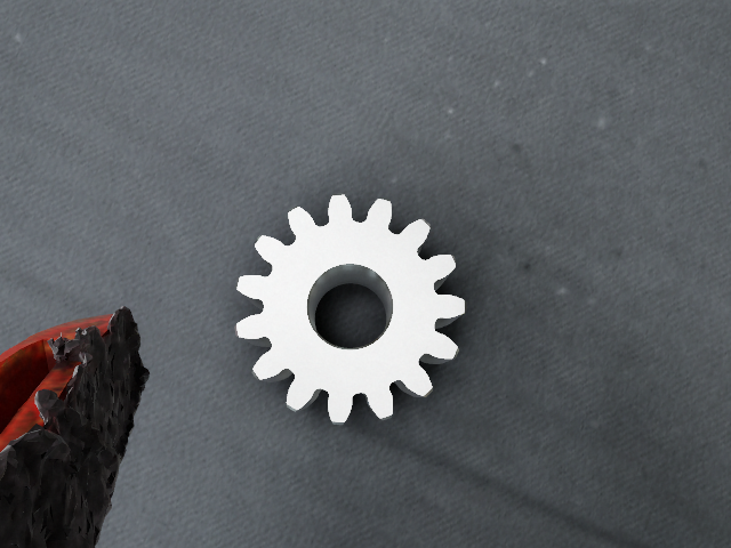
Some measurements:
[request] Please report the distance between the lens and the silver gear seen at (372, 243).
(1) 24.2 cm
(2) 15.8 cm
(3) 37.2 cm
(4) 10.2 cm
[reply] (2) 15.8 cm
[request] Out of the spot at pixel (436, 270) and the spot at pixel (649, 57), which is closer in?
(1) the spot at pixel (436, 270)
(2) the spot at pixel (649, 57)
[reply] (1) the spot at pixel (436, 270)
[request] How far from the camera would you say the spot at pixel (22, 411) is?
(1) 2.9 cm
(2) 1.4 cm
(3) 6.4 cm
[reply] (3) 6.4 cm
